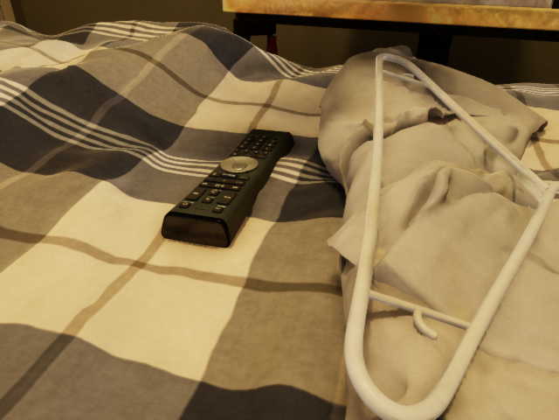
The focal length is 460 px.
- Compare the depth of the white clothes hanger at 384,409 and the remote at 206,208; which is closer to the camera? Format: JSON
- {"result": "white clothes hanger"}
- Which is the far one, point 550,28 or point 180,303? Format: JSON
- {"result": "point 550,28"}
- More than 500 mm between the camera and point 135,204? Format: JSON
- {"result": false}
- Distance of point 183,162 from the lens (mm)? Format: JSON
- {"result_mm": 458}
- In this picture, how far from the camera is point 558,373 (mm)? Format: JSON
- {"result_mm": 179}
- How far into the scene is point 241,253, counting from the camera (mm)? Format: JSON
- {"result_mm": 318}
